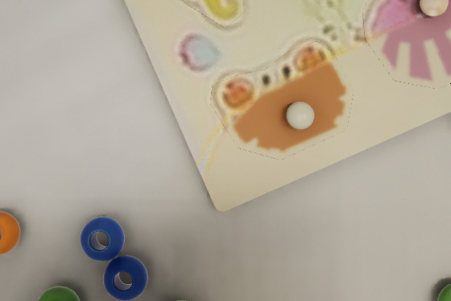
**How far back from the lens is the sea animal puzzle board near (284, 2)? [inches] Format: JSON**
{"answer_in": 9.3}

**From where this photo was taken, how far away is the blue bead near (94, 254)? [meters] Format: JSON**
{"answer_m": 0.223}

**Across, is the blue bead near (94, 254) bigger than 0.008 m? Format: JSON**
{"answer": true}

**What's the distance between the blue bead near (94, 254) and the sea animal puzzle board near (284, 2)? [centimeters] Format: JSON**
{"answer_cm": 13.8}

